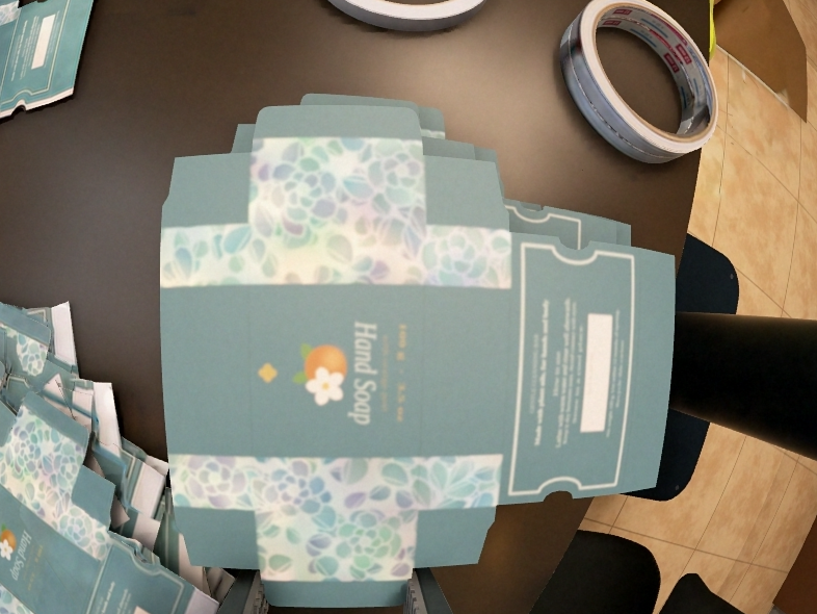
Current distance from fingertips to the white tape roll located at [364, 2]? Give it in millimeters.
248 mm
How far does the tape roll located at [574, 91] sit to either side of the jaws? Give it in millimeters.
Right 117 mm
wrist view, fingers at the tape roll located at [574, 91], up or down?
Up
How far is it, along the gripper's heading, from the fingertips to the tape roll located at [574, 91]? Give it in millimeters.
64 mm
